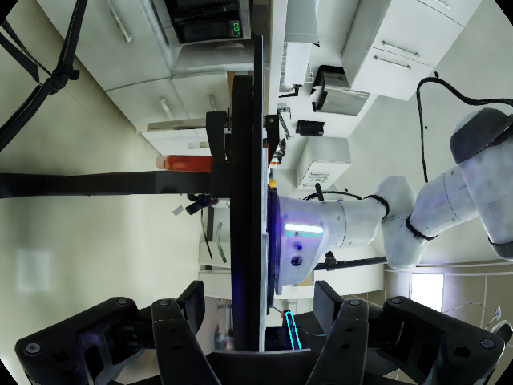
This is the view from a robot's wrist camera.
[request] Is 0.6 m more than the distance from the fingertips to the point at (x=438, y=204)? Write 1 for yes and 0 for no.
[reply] 1
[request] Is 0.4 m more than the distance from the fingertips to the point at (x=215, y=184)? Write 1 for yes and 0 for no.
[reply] 1
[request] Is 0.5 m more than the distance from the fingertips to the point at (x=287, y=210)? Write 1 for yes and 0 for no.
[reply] 1
